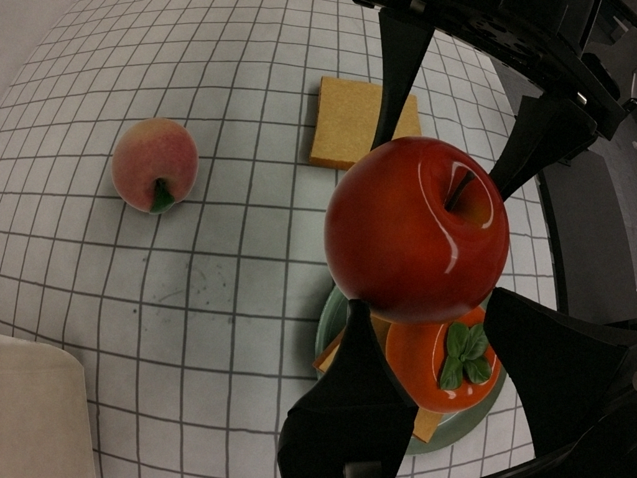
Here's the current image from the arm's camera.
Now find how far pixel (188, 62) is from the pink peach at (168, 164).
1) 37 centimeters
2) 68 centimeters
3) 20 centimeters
3) 20 centimeters
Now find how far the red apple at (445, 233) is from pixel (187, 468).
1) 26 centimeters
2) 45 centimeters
1) 26 centimeters
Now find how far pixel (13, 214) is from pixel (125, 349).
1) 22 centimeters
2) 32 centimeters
1) 22 centimeters
